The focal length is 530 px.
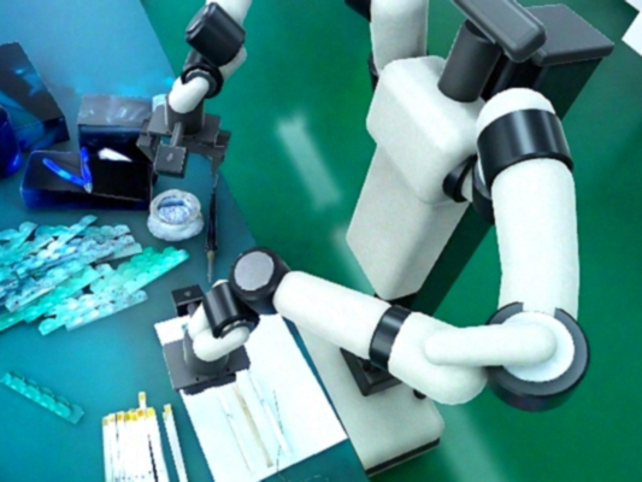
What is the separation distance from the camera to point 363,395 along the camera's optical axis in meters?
1.457

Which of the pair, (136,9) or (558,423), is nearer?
(136,9)

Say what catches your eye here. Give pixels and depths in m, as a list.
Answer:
- white sheet [318, 430]: 0.805 m
- short whitish cylinder [158, 229]: 0.984 m
- white strip [165, 406]: 0.782 m
- dark rectangular case [133, 182]: 1.004 m

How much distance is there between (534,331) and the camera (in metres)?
0.448

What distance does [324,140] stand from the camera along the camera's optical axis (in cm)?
239.7

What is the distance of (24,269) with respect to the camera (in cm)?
85.6

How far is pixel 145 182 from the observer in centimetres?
101.4

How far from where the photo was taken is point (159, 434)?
759mm

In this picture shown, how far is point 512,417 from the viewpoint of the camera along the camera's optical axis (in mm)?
1715

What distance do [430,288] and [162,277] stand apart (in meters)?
0.544

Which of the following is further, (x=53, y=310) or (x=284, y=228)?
(x=284, y=228)

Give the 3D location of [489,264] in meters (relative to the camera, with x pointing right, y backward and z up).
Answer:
(0.652, -2.106, -0.091)

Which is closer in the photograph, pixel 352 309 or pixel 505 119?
pixel 352 309

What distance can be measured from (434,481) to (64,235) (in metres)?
1.211

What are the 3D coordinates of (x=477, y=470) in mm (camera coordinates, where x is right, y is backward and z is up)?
(457, -1587, -671)

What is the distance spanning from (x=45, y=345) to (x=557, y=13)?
89.2 cm

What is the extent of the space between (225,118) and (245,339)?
75.45 inches

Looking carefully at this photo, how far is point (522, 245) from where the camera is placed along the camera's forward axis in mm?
515
